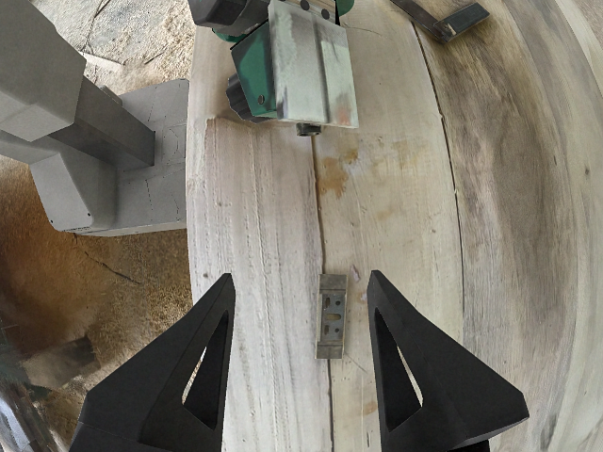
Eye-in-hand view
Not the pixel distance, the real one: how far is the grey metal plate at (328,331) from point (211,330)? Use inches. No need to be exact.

7 in

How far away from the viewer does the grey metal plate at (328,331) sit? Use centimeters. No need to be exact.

25 cm

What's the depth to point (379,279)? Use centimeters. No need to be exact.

10 cm

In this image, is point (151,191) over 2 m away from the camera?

no

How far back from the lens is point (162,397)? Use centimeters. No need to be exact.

5 cm

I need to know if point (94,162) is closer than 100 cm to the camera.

yes

